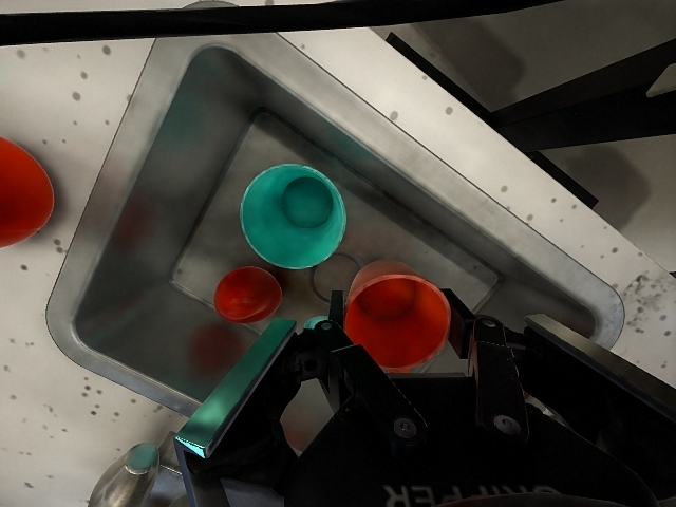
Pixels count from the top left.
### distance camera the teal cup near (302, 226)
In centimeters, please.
~19.3 cm

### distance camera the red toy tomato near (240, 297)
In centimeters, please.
~16.7 cm

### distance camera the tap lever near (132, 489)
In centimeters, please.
~10.8 cm

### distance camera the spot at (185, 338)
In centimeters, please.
~17.9 cm

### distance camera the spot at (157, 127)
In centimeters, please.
~11.4 cm

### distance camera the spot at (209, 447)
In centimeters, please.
~6.6 cm

